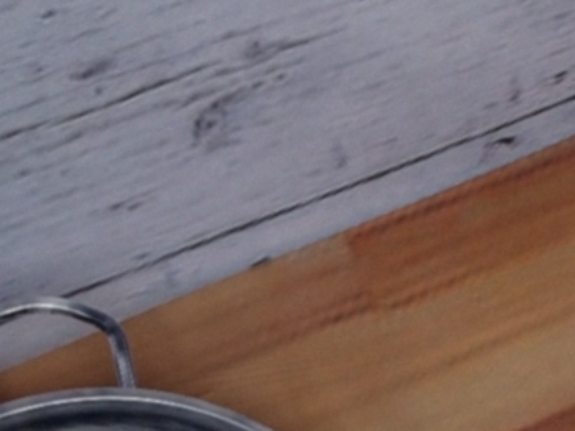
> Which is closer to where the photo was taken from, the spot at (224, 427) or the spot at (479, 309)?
spot at (224, 427)
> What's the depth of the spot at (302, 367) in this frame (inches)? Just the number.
9.0
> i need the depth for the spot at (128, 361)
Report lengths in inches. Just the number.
7.9
